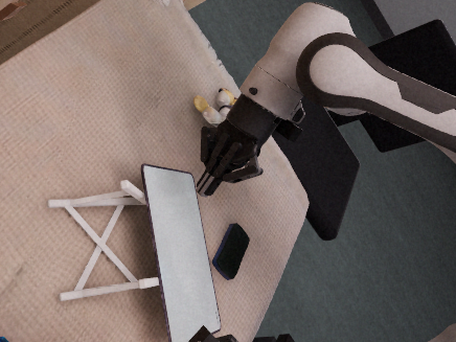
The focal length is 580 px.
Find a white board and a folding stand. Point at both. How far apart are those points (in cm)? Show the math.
White board: pixel (186, 295), depth ≈ 98.9 cm
Folding stand: pixel (132, 283), depth ≈ 88.3 cm
Offset across the image ≈ 10.3 cm
Depth offset = 98.9 - 88.3 = 10.6 cm
Straight-line distance = √(offset across the image² + depth offset²) = √(10.3² + 10.6²) = 14.8 cm
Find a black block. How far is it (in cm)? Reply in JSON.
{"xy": [231, 250], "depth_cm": 115.0}
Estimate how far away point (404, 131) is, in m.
2.228
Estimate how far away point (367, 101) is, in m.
0.738
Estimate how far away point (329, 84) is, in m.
0.748
